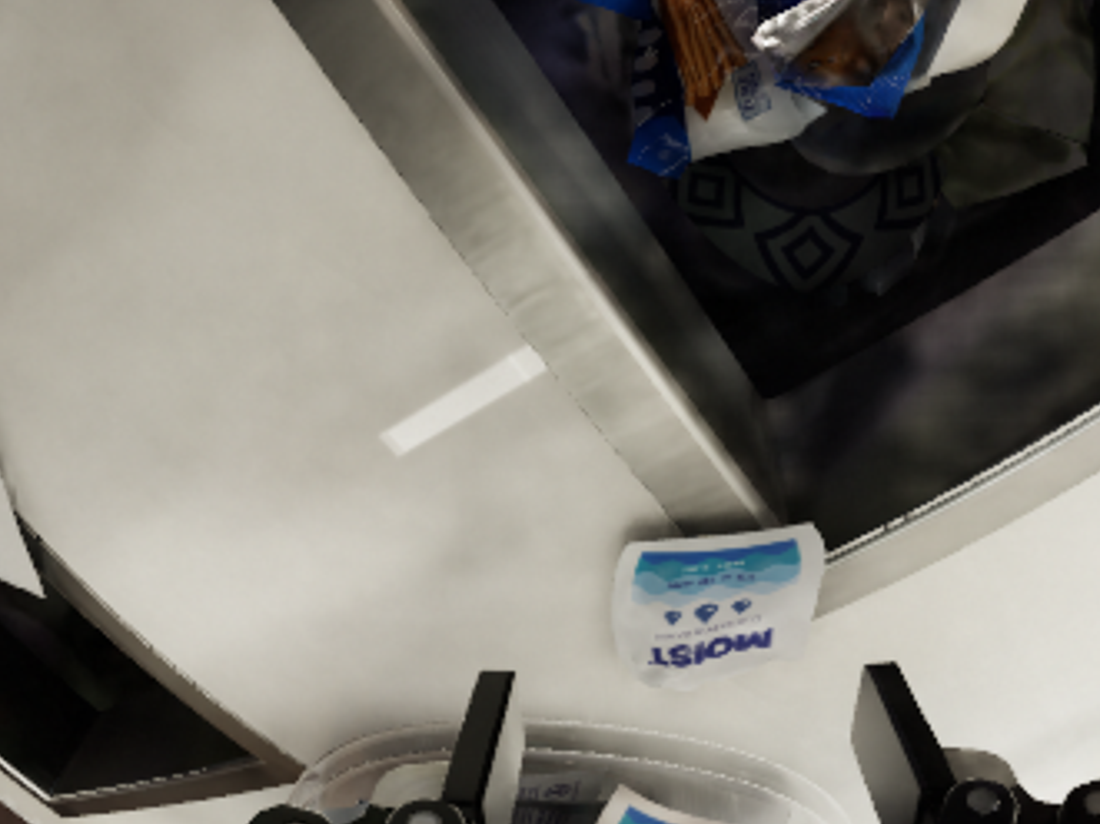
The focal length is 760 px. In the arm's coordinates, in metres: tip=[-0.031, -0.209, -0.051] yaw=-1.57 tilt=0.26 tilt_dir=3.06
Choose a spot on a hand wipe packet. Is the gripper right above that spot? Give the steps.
Hand wipe packet: pixel (656, 609)
Spot straight below the gripper: (685, 597)
Error right in the picture ≈ -0.007 m
Error up in the picture ≈ -0.005 m
Picture right, in the arm's axes = (cos(yaw), sin(yaw)) = (cos(-1.57), sin(-1.57)) = (0.001, -1.000)
Picture up, in the arm's axes = (-sin(yaw), cos(yaw)) = (1.000, 0.001)
Move = error right × picture right + error up × picture up = -0.007 × (0.001, -1.000) + (-0.005) × (1.000, 0.001) = (-0.005, 0.007) m
New position = tip + move = (-0.031, -0.209) + (-0.005, 0.007) = (-0.036, -0.202) m
Length of the move = √((-0.005)² + 0.007²) = 0.009 m
Lined up (within 0.02 m)? 0.009 < 0.02, so yes
